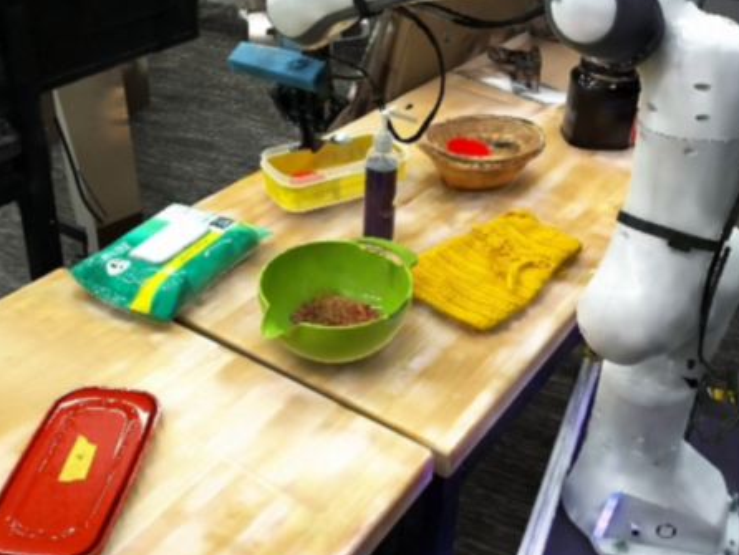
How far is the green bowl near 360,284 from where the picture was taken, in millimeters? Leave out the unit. 1184
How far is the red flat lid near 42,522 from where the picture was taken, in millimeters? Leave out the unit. 875
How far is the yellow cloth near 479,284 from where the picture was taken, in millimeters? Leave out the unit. 1229
